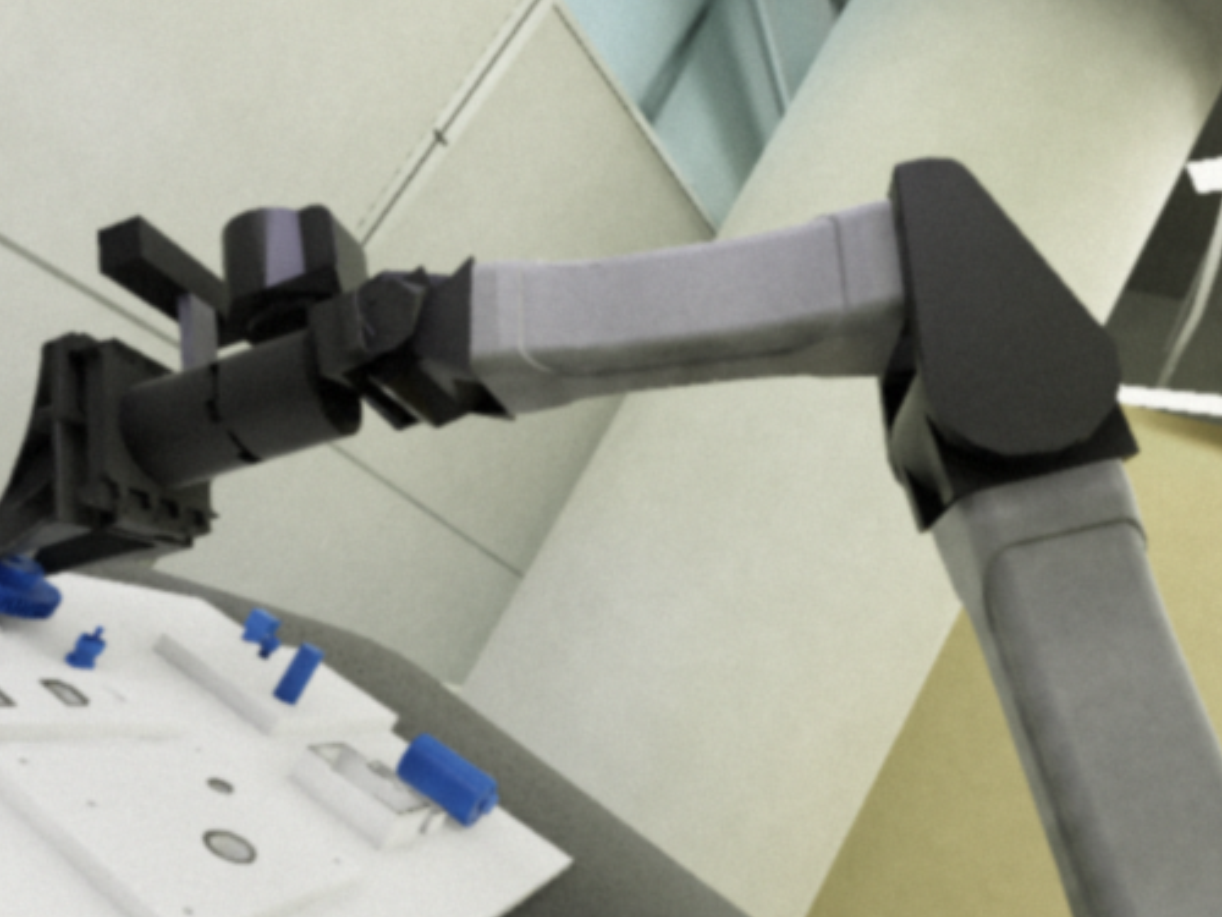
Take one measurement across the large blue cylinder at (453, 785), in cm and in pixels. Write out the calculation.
Physical size ~ 6.2 cm
Opposite edges: (405, 750), (485, 808)
Apparent size = sqrt((485 - 405)**2 + (808 - 750)**2) = 99 px
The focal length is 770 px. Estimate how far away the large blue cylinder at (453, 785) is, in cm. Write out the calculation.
Distance from the camera = focal length * physical size / apparent size = 770 * 6.2 / 99 = 48.2 cm
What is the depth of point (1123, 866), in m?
0.248
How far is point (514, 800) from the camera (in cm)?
61.4
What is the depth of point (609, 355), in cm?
33.5
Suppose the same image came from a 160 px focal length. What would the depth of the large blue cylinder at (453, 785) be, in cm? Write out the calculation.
Distance from the camera = focal length * physical size / apparent size = 160 * 6.2 / 99 = 10.0 cm
